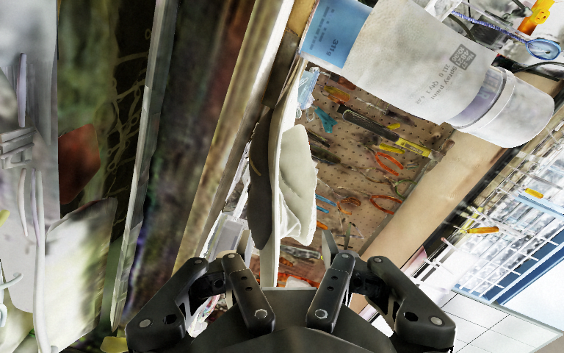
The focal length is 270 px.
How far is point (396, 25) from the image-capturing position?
0.244m

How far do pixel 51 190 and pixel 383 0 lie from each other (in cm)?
36.3

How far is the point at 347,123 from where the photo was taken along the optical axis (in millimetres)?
847

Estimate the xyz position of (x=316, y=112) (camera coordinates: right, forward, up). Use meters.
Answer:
(0.103, 0.822, 0.194)

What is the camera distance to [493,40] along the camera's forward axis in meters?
0.673

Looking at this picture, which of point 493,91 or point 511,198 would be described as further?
point 511,198

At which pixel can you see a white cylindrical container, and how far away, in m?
(388, 38), 0.248 m

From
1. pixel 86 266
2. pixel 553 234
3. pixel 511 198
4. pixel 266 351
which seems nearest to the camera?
pixel 266 351

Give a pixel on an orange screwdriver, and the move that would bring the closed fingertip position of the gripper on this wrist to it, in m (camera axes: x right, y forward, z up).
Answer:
(476, 231), offset (0.452, 0.421, -0.079)

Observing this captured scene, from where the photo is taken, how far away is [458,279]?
2.413ft

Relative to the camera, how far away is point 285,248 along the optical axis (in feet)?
3.354

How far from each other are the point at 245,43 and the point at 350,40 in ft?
0.350

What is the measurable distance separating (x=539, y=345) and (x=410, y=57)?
1263 mm

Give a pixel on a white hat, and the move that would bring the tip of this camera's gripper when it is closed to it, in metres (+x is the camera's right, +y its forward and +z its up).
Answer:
(280, 167), offset (-0.005, 0.146, 0.062)

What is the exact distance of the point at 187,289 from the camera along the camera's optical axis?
5.60 inches

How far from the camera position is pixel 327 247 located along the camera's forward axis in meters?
0.188

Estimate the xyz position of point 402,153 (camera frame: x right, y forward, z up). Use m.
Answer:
(0.371, 0.833, 0.071)

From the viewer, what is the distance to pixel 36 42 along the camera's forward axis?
0.598ft

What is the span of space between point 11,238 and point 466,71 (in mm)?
496

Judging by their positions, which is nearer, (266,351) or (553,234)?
(266,351)
